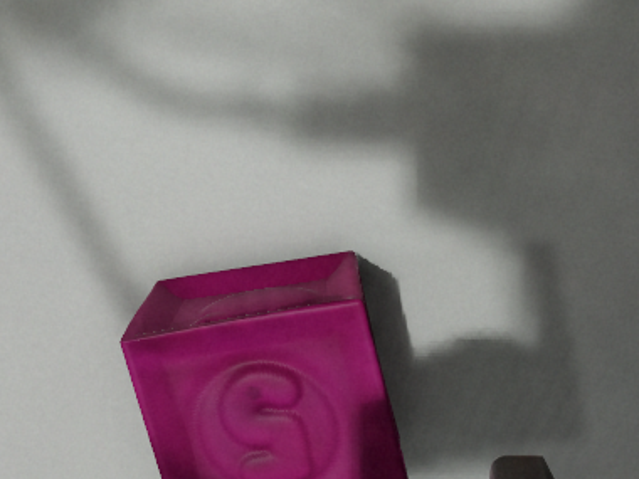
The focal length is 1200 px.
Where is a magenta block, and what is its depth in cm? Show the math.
Pixel: (253, 447)
Edges: (146, 430), (384, 380)
Size in the image = √((384 − 146)² + (430 − 380)²) = 243 px
True size ≈ 5.4 cm
Distance from the camera = focal length × true size / size in the image = 1200 × 5.4 / 243 = 26.7 cm
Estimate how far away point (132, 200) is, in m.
0.303
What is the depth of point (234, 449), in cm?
27.2
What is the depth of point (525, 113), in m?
0.297
